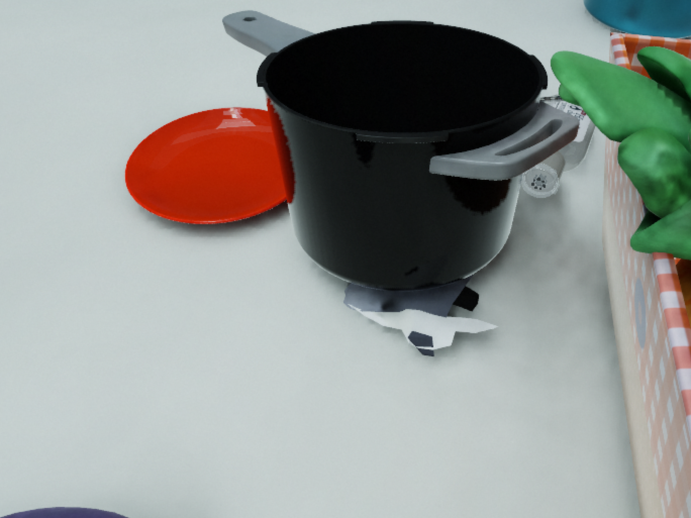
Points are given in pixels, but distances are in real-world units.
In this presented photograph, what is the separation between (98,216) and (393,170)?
18.0cm

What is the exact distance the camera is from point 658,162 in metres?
0.118

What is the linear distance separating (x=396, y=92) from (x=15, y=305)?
20.4 cm

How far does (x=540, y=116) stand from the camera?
0.205 meters

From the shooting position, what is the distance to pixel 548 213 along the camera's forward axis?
0.285 meters

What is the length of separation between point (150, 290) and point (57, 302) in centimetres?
3.9

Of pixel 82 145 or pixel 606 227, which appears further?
pixel 82 145

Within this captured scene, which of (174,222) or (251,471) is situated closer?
(251,471)

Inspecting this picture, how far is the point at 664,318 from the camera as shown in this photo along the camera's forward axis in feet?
0.395

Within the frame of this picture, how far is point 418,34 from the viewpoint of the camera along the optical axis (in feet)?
0.881

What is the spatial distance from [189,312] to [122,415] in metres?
0.050

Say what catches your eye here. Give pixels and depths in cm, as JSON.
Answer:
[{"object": "black pot", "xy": [386, 149], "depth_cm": 18.7}]

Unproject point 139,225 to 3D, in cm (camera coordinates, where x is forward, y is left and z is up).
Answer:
(29.6, 10.3, 1.7)

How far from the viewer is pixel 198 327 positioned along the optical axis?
250 millimetres

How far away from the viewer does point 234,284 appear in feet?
0.871

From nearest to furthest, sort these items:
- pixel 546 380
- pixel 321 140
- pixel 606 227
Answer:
pixel 321 140
pixel 546 380
pixel 606 227

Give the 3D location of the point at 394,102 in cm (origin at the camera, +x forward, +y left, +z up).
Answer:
(29.2, -2.6, 8.3)

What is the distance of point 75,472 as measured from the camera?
0.691 feet
